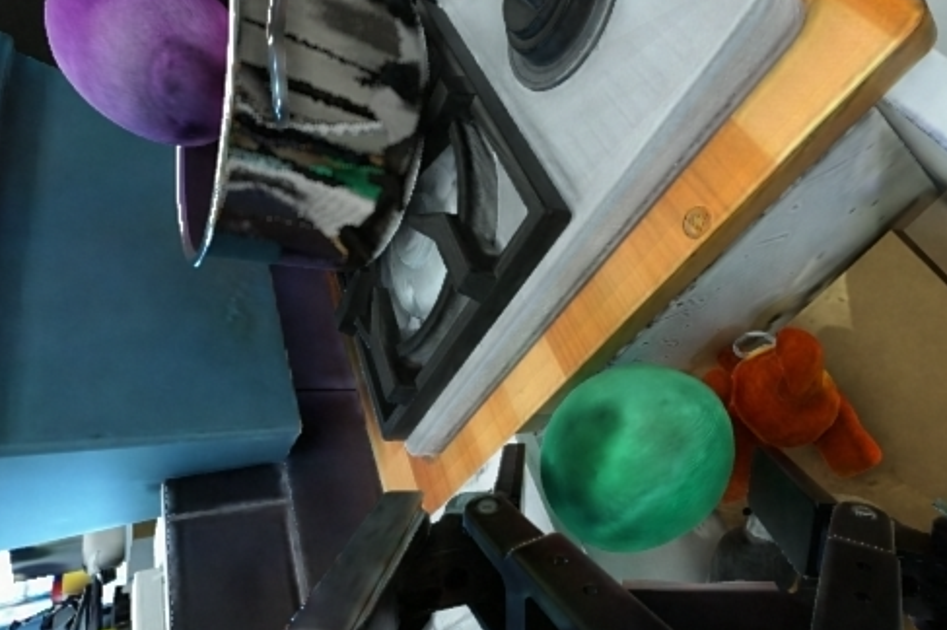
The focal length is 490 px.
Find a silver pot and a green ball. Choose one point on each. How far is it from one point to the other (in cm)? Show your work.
Silver pot: pixel (292, 2), depth ≈ 14.2 cm
Green ball: pixel (619, 467), depth ≈ 13.6 cm
Offset across the image ≈ 16.3 cm
Depth offset = 14.2 - 13.6 = 0.6 cm
Distance = √(offset across the image² + depth offset²) = √(16.3² + 0.6²) = 16.3 cm
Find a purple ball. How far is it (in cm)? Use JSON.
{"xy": [168, 63], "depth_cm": 17.0}
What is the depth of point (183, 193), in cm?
21.8
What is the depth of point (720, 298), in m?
0.17
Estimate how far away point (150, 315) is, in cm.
22.3
